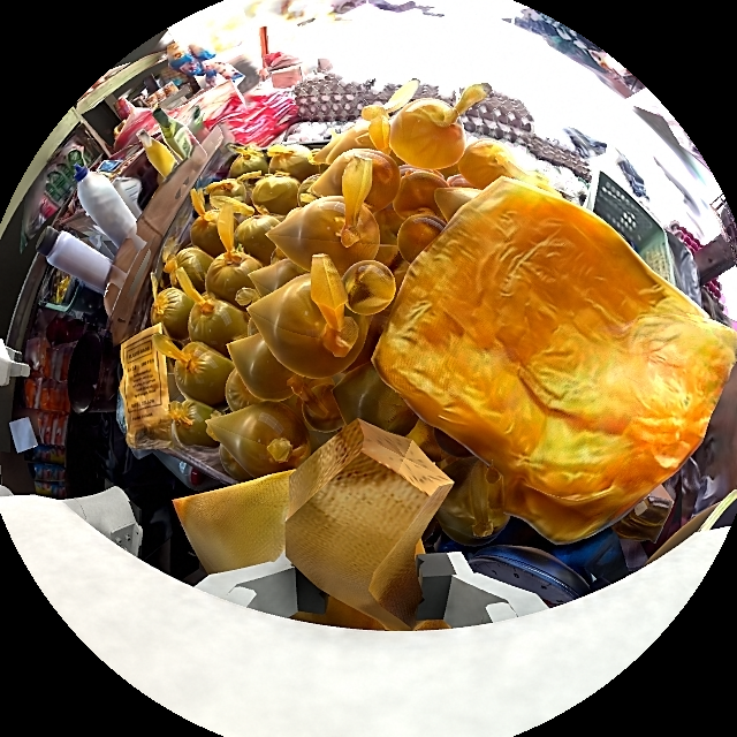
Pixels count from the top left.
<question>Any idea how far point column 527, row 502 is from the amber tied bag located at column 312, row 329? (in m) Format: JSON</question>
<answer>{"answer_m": 0.304}</answer>
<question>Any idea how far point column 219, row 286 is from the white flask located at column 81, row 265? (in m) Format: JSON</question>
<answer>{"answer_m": 0.328}</answer>
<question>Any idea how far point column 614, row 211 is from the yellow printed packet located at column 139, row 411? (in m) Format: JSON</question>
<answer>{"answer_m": 1.123}</answer>
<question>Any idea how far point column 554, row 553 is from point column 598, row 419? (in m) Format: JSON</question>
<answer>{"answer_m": 0.161}</answer>
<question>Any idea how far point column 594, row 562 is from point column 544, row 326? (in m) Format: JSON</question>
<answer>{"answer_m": 0.275}</answer>
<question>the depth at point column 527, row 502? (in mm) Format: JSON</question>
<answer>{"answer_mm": 245}</answer>
